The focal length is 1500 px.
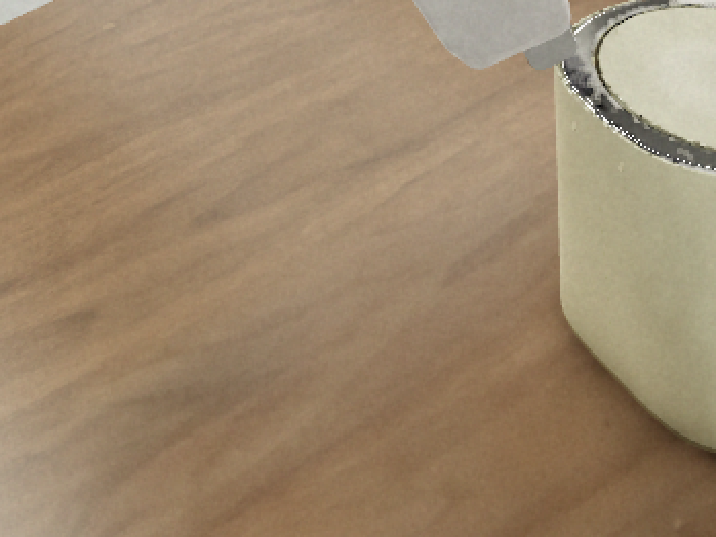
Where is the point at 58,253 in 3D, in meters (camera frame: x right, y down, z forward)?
(-0.151, -0.008, 0.753)

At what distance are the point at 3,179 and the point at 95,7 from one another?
14.4 centimetres

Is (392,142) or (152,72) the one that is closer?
(392,142)

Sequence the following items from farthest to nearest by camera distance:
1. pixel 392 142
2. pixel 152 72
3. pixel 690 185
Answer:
pixel 152 72 > pixel 392 142 > pixel 690 185

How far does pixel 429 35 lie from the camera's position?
828 mm

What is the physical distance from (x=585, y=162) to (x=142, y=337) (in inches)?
9.83

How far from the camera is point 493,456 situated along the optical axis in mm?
640

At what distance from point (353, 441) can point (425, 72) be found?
0.790ft

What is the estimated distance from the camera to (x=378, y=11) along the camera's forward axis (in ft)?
2.784

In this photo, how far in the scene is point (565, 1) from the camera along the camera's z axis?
1.445 ft

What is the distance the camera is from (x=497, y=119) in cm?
77.7

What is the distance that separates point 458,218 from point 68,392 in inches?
8.04

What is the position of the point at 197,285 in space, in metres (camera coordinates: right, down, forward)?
(-0.077, 0.008, 0.726)

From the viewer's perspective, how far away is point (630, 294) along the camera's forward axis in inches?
23.23

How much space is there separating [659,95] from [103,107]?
0.375 m

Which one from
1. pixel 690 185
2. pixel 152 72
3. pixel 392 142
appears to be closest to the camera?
pixel 690 185

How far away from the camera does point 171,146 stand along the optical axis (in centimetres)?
79.5

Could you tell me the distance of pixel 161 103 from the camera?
2.689 ft

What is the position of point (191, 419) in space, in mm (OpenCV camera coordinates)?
(-74, 67, 673)

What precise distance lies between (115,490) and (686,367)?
248mm

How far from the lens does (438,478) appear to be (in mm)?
636
